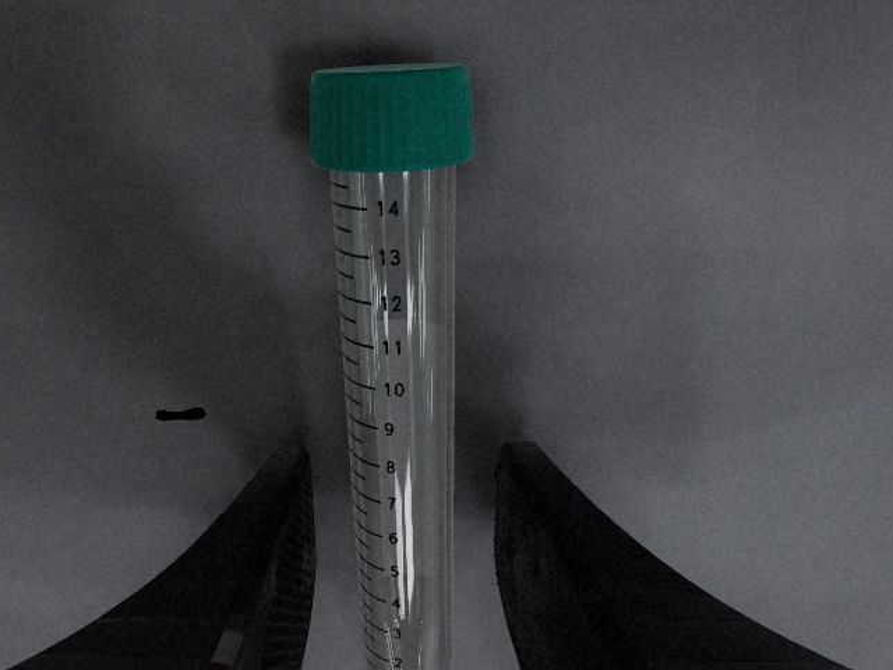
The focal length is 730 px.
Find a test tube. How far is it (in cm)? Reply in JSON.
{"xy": [417, 458], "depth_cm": 10.4}
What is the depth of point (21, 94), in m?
0.10
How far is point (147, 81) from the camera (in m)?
0.10
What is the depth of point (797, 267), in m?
0.11
